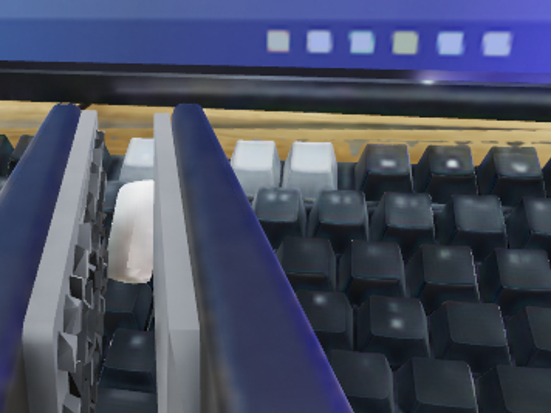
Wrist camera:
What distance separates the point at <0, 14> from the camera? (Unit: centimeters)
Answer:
Estimated at 21.0 cm.
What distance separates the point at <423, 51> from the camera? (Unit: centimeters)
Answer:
Estimated at 20.8 cm.
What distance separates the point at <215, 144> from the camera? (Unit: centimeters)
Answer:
Estimated at 7.1 cm.
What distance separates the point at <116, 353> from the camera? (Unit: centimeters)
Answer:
Estimated at 16.4 cm.
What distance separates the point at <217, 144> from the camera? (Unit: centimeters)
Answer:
Estimated at 7.1 cm.
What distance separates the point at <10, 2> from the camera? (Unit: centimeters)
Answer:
Estimated at 20.7 cm.
